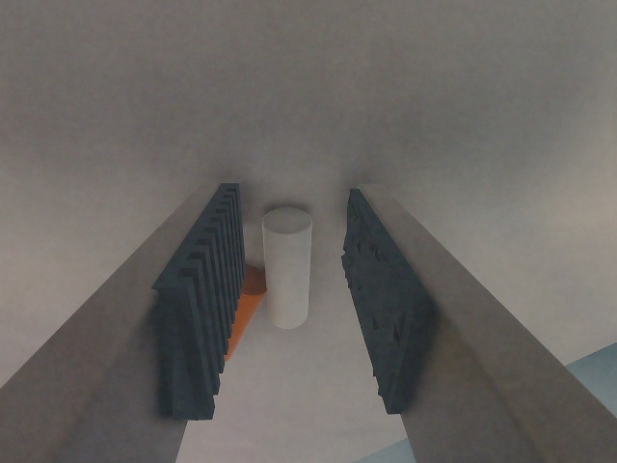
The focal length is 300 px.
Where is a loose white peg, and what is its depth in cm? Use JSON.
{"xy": [292, 290], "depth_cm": 9.4}
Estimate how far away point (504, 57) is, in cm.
7.3
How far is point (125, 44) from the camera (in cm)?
6.8
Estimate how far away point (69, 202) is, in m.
0.09
